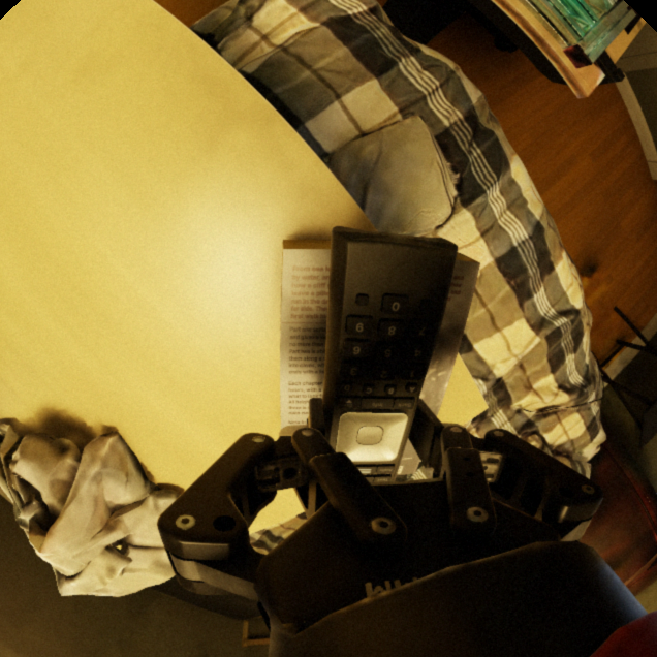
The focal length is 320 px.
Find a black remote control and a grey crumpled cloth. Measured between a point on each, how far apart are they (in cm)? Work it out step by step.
Black remote control: pixel (397, 344), depth ≈ 12.5 cm
Grey crumpled cloth: pixel (84, 498), depth ≈ 18.3 cm
Gap in the image plane ≈ 25.3 cm
Depth gap = 18.3 - 12.5 = 5.8 cm
Straight-line distance = √(gap in the image plane² + depth gap²) = √(25.3² + 5.8²) = 26.0 cm
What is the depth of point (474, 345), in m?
0.691
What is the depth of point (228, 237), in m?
0.167
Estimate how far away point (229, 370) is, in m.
0.209
